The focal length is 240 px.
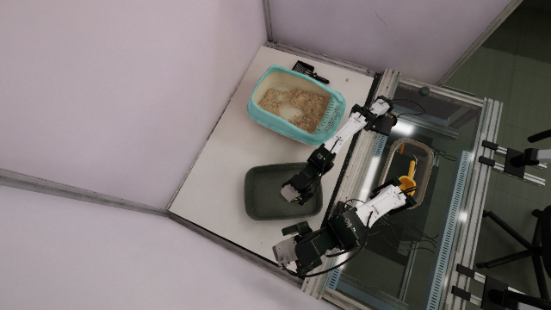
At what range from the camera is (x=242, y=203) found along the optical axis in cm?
114.4

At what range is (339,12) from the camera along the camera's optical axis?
1173 mm

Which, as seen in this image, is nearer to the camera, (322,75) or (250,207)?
(250,207)

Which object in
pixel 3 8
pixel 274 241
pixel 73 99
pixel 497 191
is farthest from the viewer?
pixel 497 191

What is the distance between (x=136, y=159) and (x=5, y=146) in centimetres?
37.3

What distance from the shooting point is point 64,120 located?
60.2cm

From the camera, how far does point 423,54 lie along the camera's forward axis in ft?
3.876

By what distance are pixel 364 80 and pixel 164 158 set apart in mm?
1127

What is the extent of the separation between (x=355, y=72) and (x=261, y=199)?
897mm

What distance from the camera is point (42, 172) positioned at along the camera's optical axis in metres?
0.601

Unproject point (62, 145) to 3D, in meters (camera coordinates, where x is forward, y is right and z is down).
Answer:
(0.620, -0.561, -0.026)

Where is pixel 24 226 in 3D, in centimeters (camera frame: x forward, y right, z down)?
(38.4, -41.0, 11.6)

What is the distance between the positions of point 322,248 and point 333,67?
1124mm

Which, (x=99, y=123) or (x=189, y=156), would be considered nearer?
(x=99, y=123)

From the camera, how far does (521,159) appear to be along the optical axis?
1.057 meters

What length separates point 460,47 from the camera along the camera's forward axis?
1074 mm

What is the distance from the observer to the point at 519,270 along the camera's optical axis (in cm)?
160.6
